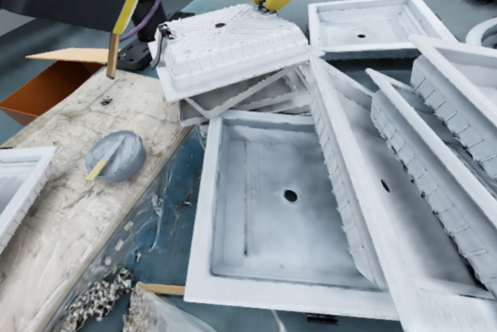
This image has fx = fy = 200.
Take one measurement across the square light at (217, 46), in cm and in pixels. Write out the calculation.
Physical size ~ 13.9 cm
Edges: (151, 67), (293, 23)
Size in pixels = sqrt((293 - 151)**2 + (67 - 23)**2) = 149 px
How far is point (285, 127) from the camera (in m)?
0.186
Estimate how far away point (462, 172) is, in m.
0.084
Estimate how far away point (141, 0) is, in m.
0.327
